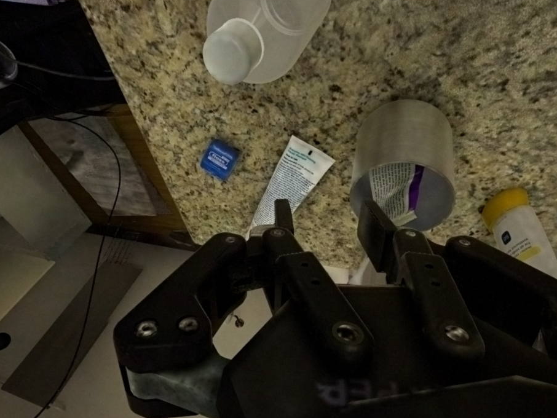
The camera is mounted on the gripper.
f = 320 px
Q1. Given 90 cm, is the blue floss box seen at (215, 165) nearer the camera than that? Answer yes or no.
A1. yes

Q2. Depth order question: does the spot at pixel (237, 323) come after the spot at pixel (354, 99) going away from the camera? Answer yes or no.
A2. yes

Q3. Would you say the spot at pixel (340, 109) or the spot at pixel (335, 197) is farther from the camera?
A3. spot at pixel (335, 197)

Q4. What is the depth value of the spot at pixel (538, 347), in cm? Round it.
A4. 9

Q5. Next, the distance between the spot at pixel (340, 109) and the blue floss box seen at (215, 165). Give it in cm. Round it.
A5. 18

